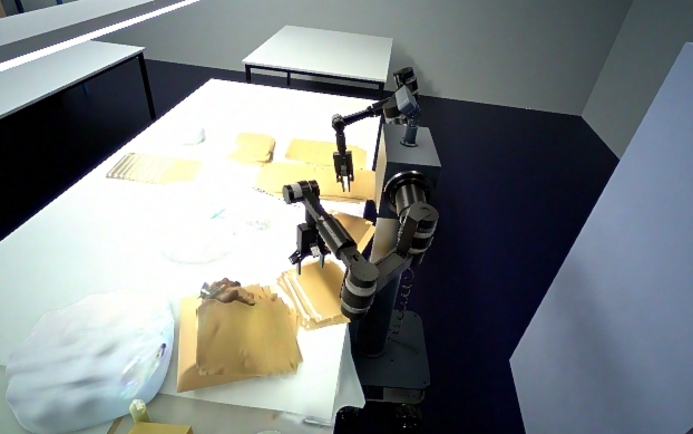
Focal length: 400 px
Need to know if the brown sheet located at column 329, row 276 is further from the camera than pixel column 352, row 322. -> nope
What's the depth to pixel column 623, row 181? -> 158 centimeters
Please report the distance between the lens and pixel column 290, row 306. -> 158 centimeters
Report the point-to-point distance between the brown sheet located at column 329, row 276 and pixel column 421, row 235. -> 69 centimeters
